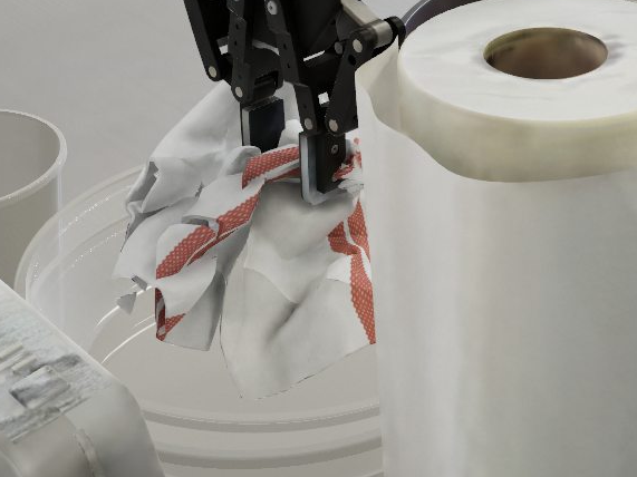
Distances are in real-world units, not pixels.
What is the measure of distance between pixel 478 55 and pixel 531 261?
95mm

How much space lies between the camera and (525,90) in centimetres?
53.0

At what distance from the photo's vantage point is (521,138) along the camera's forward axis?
1.686 feet

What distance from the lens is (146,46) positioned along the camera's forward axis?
1.270 meters

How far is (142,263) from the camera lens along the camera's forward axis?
773mm

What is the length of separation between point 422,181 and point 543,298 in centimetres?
5.2

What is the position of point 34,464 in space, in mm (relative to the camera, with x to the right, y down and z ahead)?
(-110, 88, 647)

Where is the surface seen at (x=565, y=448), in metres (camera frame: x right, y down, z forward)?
(0.080, 0.068, 0.529)

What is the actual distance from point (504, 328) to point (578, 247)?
0.035m

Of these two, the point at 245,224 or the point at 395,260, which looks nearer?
the point at 395,260

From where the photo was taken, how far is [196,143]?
2.752 ft

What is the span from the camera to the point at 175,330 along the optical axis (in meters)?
0.781

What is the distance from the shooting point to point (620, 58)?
0.546 meters

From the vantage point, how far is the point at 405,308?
1.798 ft

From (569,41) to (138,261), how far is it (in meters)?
0.280
